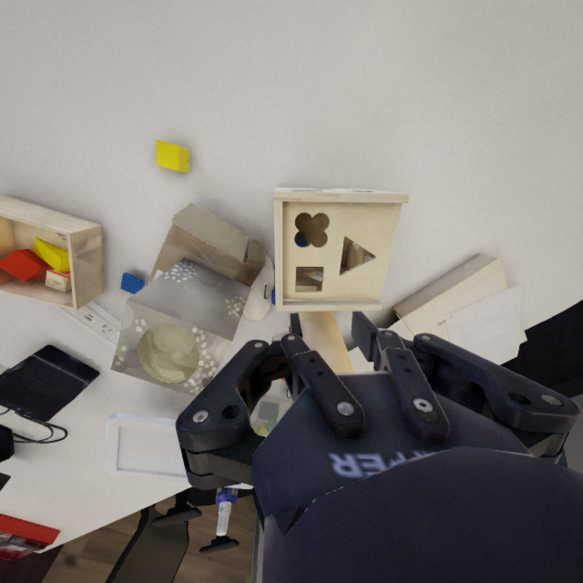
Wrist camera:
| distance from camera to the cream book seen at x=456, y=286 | 38.3 cm |
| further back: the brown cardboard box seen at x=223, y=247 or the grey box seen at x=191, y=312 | the brown cardboard box |
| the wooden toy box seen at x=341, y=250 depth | 25.2 cm |
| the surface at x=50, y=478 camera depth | 68.8 cm |
